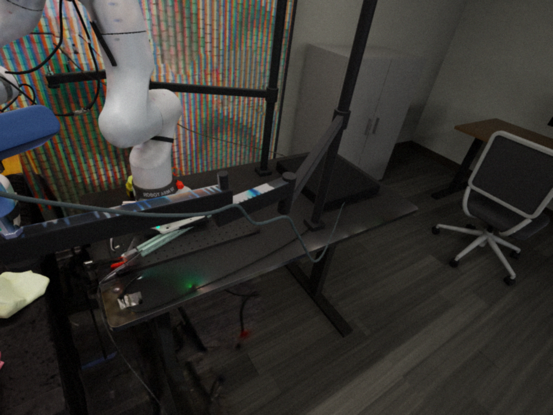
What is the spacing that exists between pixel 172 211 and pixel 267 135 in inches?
37.50

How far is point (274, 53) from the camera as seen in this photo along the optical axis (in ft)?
3.586

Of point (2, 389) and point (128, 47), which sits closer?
point (2, 389)

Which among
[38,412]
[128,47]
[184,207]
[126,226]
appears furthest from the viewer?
[128,47]

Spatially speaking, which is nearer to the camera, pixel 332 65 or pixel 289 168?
pixel 289 168

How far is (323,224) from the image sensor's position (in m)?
1.107

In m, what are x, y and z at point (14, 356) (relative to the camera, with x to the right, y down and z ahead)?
(-0.525, 0.299, 0.613)

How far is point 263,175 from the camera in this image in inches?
53.82

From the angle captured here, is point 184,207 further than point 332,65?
No

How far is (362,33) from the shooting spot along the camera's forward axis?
2.470 ft

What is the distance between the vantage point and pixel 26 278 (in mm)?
723

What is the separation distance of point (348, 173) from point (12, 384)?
1.247 meters

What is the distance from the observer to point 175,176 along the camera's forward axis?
957 mm

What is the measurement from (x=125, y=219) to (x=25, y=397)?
0.489m

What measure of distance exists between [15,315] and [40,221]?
0.559 meters

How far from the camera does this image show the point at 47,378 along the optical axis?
58.9cm

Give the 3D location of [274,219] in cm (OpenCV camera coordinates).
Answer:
(-0.3, 1.7, 42.3)

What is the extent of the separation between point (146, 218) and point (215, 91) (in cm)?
89.4

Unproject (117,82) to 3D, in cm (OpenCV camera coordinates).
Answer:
(-36.3, -28.6, 70.2)

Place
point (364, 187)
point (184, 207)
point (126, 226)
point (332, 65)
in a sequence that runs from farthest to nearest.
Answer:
point (332, 65) → point (364, 187) → point (184, 207) → point (126, 226)

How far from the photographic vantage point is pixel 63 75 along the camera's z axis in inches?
37.92

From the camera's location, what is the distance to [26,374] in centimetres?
59.0

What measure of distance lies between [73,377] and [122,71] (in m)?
0.711
